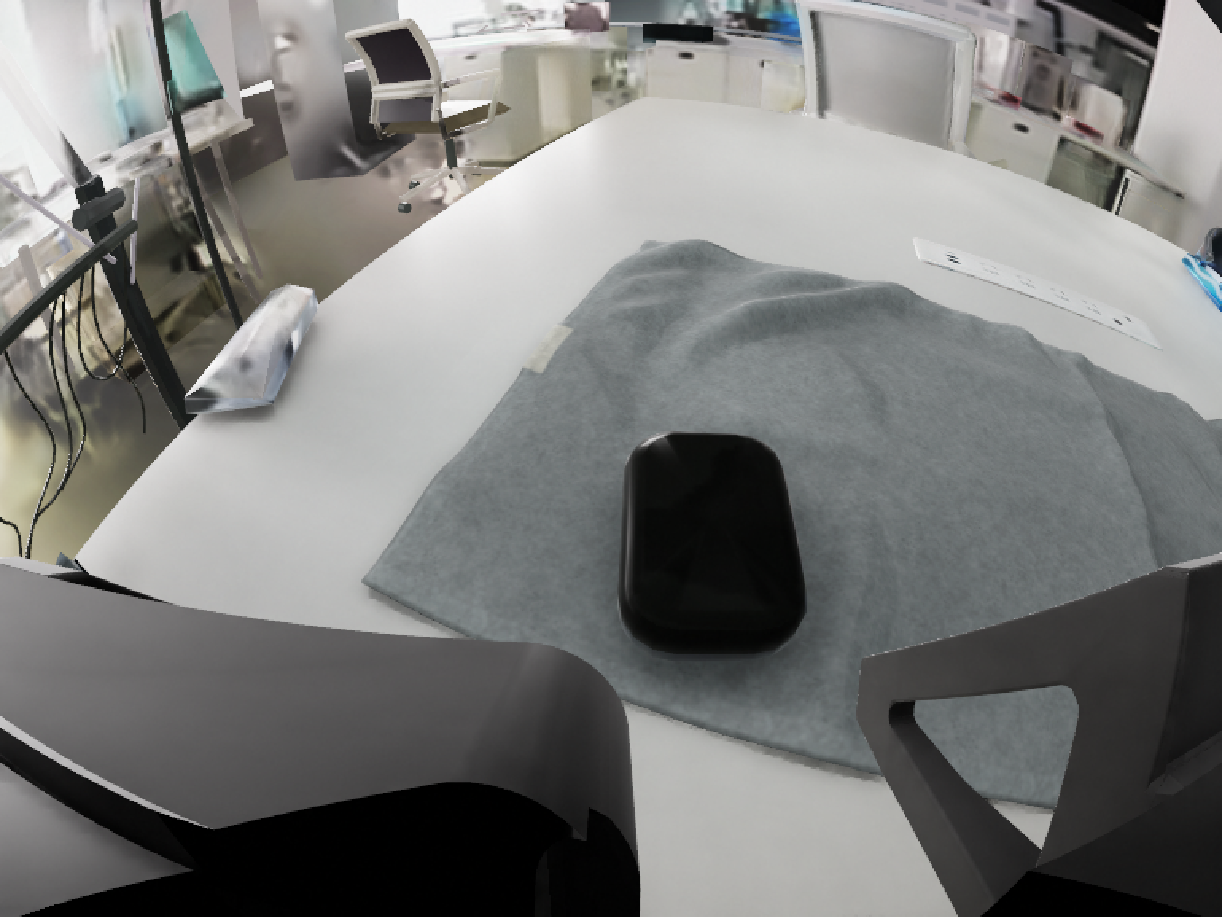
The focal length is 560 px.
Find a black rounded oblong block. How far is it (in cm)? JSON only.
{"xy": [718, 600], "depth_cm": 17.0}
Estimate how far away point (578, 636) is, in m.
0.198
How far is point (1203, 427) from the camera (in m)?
0.261
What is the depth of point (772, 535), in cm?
18.7
